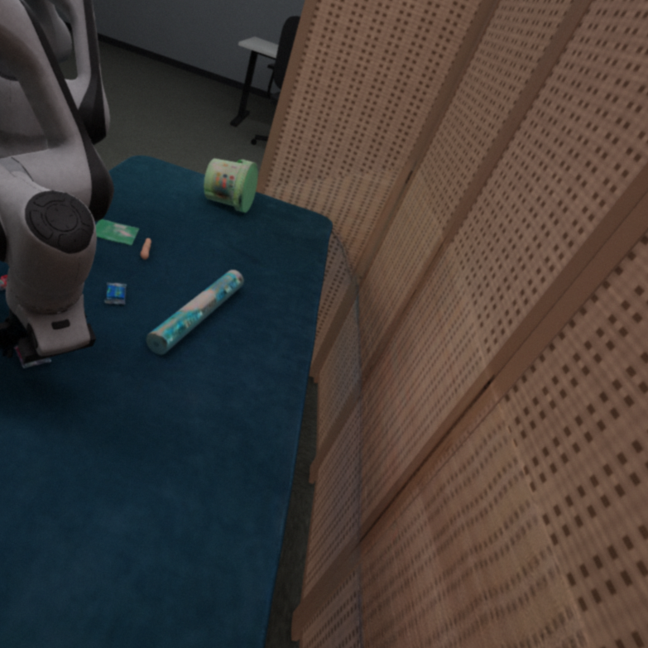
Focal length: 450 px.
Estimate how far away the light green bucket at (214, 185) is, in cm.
128.6
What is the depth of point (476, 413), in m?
0.663
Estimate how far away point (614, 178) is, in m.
0.539
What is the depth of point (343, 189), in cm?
152.3
